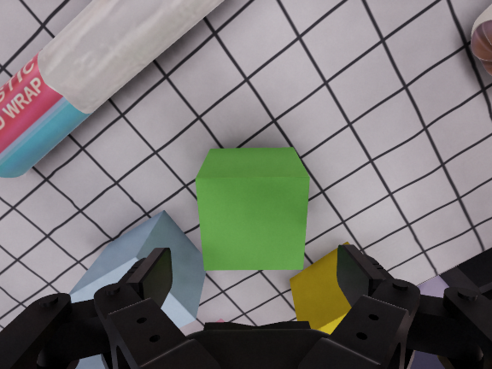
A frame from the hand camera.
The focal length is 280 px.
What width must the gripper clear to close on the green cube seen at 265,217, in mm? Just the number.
70
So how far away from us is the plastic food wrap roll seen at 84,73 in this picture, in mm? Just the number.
171
